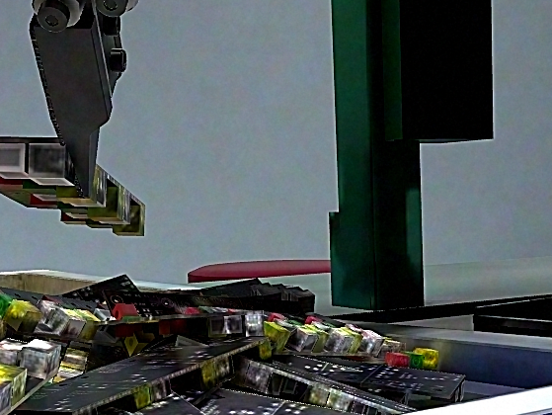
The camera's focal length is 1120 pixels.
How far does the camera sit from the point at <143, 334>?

The depth is 0.463 m.

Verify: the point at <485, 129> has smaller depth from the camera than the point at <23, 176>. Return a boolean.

false

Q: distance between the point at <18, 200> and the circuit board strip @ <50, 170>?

About 0.096 m apart.

